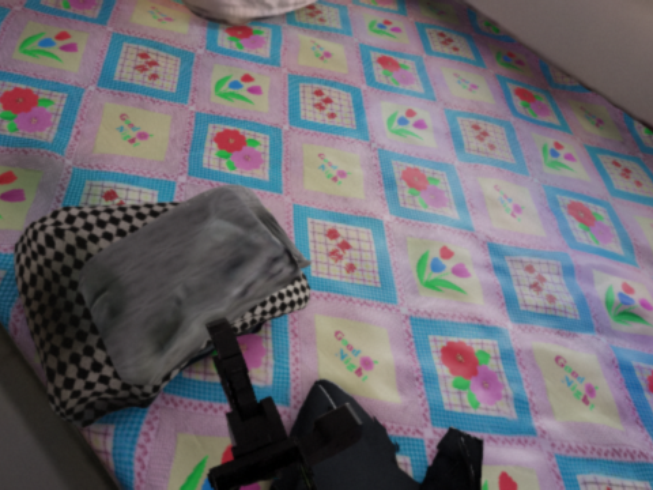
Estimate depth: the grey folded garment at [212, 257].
~67.8 centimeters.
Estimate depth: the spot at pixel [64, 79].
~107.9 centimeters.
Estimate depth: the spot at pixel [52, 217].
~75.6 centimeters.
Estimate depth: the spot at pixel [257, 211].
~76.6 centimeters.
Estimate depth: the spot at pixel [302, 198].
~108.7 centimeters.
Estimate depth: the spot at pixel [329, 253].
~101.1 centimeters.
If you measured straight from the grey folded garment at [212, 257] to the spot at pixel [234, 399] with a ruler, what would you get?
~21.9 centimeters.
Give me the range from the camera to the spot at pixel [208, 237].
~68.9 centimeters.
